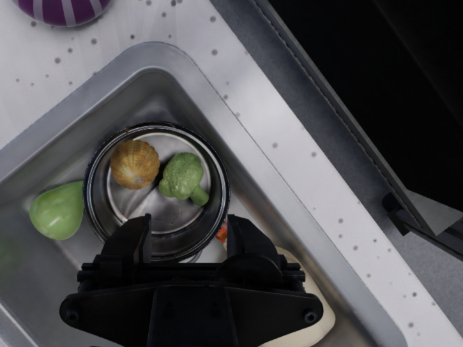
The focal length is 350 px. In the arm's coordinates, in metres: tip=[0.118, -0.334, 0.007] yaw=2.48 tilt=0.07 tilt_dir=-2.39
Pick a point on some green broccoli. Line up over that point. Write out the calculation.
Green broccoli: at (181, 176)
Where the gripper would land: (187, 199)
Error right in the image ≈ -0.005 m
Error up in the image ≈ 0.026 m
Image right, in the arm's axes = (cos(yaw), sin(yaw)) = (cos(2.48), sin(2.48)) = (-0.789, 0.614)
Image up, in the arm's axes = (-sin(yaw), cos(yaw)) = (-0.614, -0.789)
Move = error right · image right + error up · image up = -0.005 · (-0.789, 0.614) + 0.026 · (-0.614, -0.789) = (-0.012, -0.024) m
New position = tip + move = (0.118, -0.334) + (-0.012, -0.024) = (0.106, -0.358) m
Length of the move = √((-0.012)² + (-0.024)²) = 0.027 m
Lined up before the move (within 0.02 m)? 0.027 ≥ 0.02, so no
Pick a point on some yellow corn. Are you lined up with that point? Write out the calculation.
Yellow corn: at (129, 162)
Where the gripper would land: (187, 199)
Error right in the image ≈ -0.038 m
Error up in the image ≈ 0.036 m
Image right, in the arm's axes = (cos(yaw), sin(yaw)) = (cos(2.48), sin(2.48)) = (-0.789, 0.614)
Image up, in the arm's axes = (-sin(yaw), cos(yaw)) = (-0.614, -0.789)
Move = error right · image right + error up · image up = -0.038 · (-0.789, 0.614) + 0.036 · (-0.614, -0.789) = (0.008, -0.052) m
New position = tip + move = (0.118, -0.334) + (0.008, -0.052) = (0.126, -0.386) m
Length of the move = √(0.008² + (-0.052)²) = 0.053 m
Lined up (within 0.02 m)? 0.053 ≥ 0.02, so no
